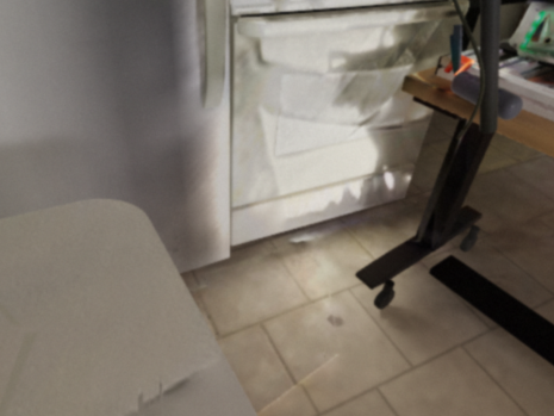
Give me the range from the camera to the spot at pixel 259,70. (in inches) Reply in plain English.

Relative to the camera, the spot at pixel 259,70 sits at a depth of 42.4 inches.

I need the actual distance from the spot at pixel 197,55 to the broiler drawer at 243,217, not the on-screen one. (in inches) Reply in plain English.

Taking depth into account, the spot at pixel 197,55 and the broiler drawer at 243,217 are 23.2 inches apart.

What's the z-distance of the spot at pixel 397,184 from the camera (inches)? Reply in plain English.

The spot at pixel 397,184 sits 64.5 inches from the camera.

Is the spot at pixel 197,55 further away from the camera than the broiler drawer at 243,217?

nope

